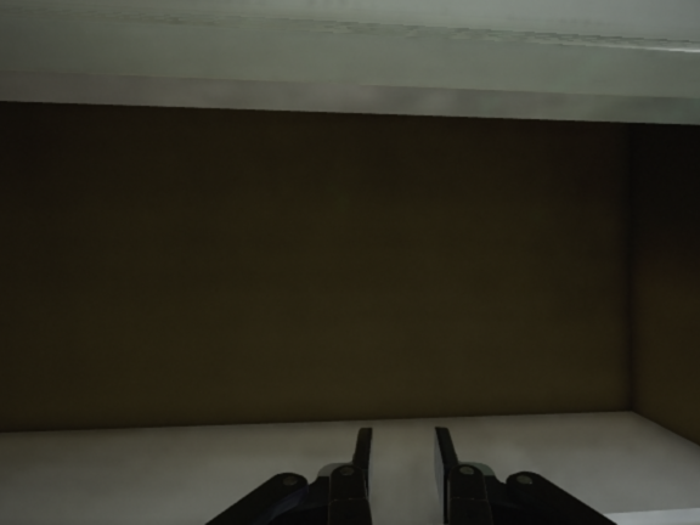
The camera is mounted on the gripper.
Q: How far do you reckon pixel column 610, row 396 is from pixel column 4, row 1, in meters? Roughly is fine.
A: 0.38 m.
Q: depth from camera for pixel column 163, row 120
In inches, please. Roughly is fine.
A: 12 in.
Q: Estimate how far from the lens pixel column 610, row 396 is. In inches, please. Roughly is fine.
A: 12 in.
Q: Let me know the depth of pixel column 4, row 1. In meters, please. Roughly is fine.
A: 0.07 m.
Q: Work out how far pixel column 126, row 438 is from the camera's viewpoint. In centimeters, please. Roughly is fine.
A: 29 cm.
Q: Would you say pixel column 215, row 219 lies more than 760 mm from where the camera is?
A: Nope.
